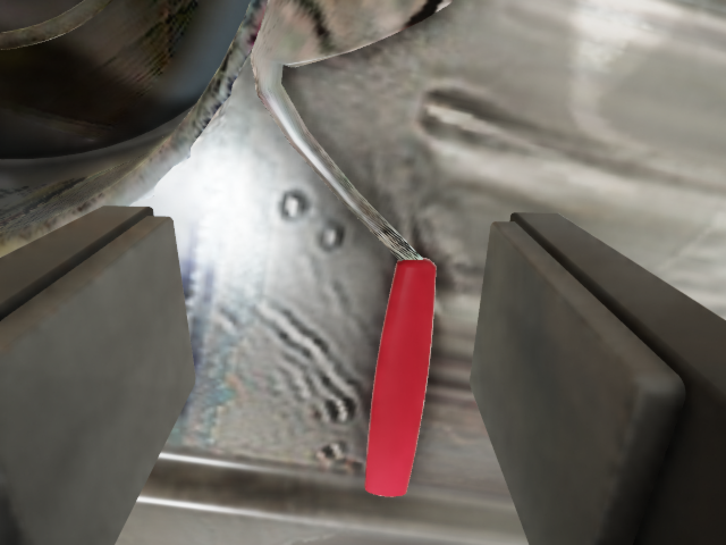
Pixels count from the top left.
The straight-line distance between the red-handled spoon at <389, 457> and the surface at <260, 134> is 8.7 cm.
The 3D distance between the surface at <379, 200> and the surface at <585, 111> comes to 4.6 cm.
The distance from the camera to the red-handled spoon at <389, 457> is 12.5 cm.
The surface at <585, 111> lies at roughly 9.7 cm from the camera.
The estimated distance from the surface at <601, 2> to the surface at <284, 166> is 7.0 cm.
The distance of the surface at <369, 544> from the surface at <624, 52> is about 14.0 cm.
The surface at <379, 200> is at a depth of 10.3 cm.
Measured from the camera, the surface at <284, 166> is 10.0 cm away.
